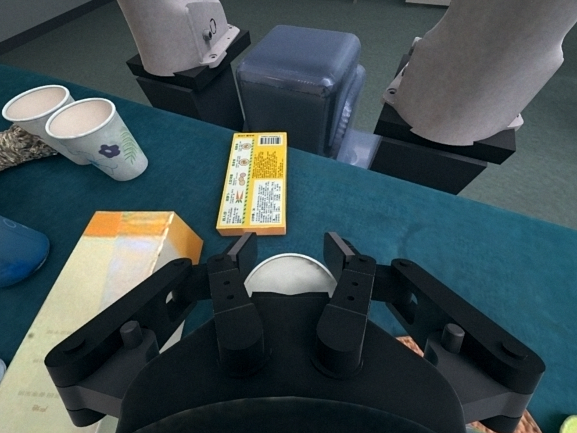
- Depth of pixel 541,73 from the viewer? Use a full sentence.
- Pixel 541,73 sits 23.3 cm from the camera.
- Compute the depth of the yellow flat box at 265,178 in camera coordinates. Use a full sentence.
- The yellow flat box at 265,178 appears at a camera distance of 26.7 cm.
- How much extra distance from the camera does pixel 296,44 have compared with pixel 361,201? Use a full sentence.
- Pixel 296,44 sits deeper in the scene than pixel 361,201, by 15.3 cm.
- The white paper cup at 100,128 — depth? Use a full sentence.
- The white paper cup at 100,128 lies at roughly 23.5 cm from the camera.
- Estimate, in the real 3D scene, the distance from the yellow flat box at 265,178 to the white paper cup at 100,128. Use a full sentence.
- The direct distance between the yellow flat box at 265,178 and the white paper cup at 100,128 works out to 18.6 cm.
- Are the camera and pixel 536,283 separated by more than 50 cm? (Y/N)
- N
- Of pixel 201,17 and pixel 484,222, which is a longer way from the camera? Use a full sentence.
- Of pixel 201,17 and pixel 484,222, the one sitting further away is pixel 201,17.
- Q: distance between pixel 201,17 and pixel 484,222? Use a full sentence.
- As the crow flies, pixel 201,17 to pixel 484,222 is 54.6 cm.
